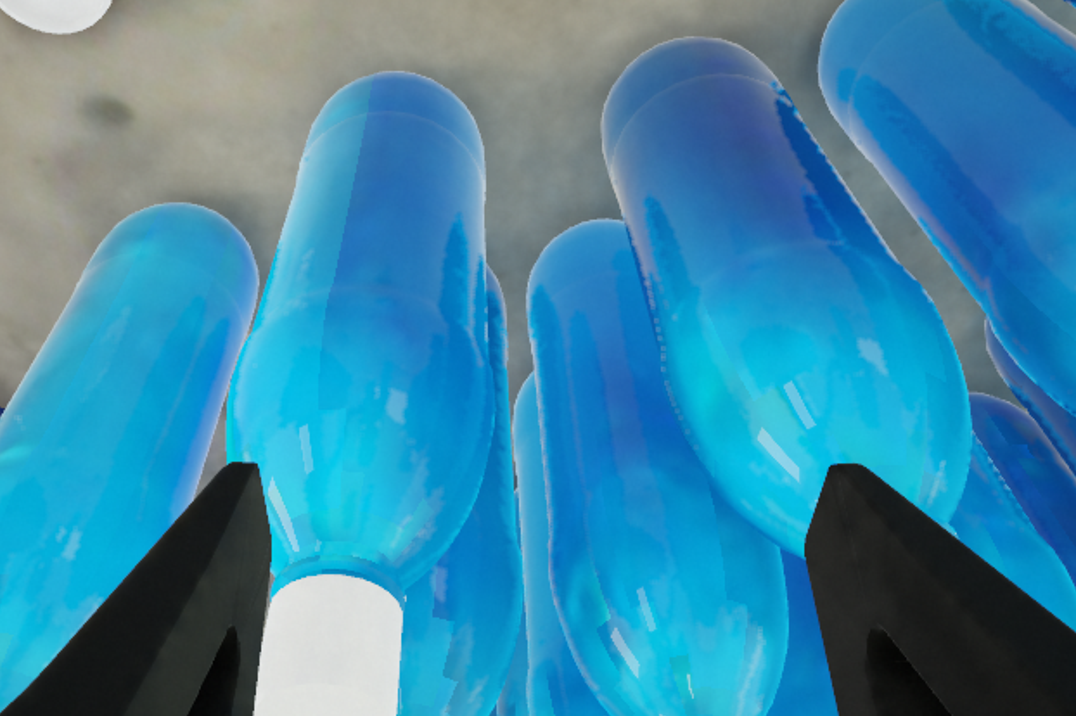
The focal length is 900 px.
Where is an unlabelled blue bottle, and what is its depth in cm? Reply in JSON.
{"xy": [369, 303], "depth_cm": 24.2}
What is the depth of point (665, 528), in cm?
27.4
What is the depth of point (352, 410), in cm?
21.9
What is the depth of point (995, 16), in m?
0.296
